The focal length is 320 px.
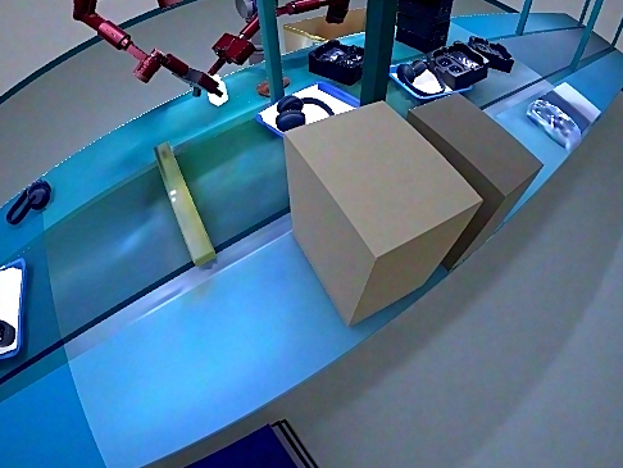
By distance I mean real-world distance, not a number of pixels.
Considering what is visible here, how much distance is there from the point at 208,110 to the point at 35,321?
0.923 metres

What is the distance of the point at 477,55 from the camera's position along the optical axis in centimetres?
110.8

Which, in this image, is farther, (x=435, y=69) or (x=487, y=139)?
(x=435, y=69)

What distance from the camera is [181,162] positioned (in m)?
0.943

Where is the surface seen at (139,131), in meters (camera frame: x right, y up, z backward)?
(-0.639, 0.395, -1.044)

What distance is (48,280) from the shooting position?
0.720 m

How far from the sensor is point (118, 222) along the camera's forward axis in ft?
2.706

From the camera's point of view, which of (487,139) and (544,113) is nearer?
(487,139)

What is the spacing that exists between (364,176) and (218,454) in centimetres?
59.7

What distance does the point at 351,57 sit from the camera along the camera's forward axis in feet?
3.921

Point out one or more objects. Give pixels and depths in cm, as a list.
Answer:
- dark navy headphones [36, 194]: 82.6 cm
- cardboard box [341, 203]: 44.1 cm

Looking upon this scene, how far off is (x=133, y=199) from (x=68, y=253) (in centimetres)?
26.9

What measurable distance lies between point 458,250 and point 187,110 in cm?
102.6

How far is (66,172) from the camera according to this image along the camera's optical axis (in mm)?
954

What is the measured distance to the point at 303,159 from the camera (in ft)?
1.612

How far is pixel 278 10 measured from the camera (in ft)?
3.343

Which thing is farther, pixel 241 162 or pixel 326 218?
pixel 241 162

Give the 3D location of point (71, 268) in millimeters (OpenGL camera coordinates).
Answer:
(-693, -95, -743)
